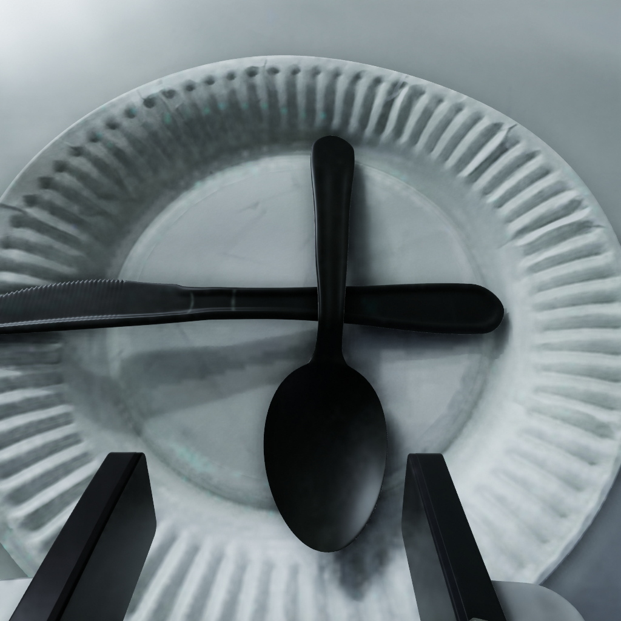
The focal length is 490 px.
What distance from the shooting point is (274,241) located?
189mm

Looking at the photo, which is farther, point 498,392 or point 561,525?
point 498,392

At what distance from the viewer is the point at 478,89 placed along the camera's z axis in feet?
0.738

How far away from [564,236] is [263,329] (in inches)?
4.41

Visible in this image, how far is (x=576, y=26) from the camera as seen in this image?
0.241 m

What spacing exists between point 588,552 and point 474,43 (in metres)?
0.223

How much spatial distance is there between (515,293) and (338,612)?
4.71 inches

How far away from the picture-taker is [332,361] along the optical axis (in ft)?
0.523

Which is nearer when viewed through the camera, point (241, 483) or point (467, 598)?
point (467, 598)

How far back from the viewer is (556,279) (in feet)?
0.554

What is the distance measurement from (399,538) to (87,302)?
0.408 ft

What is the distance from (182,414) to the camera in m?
0.162

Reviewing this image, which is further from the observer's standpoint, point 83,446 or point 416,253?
point 416,253

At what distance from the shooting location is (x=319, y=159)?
196 millimetres

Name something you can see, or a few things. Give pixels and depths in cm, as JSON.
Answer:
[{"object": "black spoon", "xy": [339, 469], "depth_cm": 15.0}, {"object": "black knife", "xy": [26, 304], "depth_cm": 16.1}]

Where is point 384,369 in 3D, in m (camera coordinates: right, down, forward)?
(0.025, 0.020, 0.167)

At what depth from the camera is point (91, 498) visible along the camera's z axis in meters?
0.085

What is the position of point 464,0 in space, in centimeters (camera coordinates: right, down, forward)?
(7.9, -16.0, 25.1)
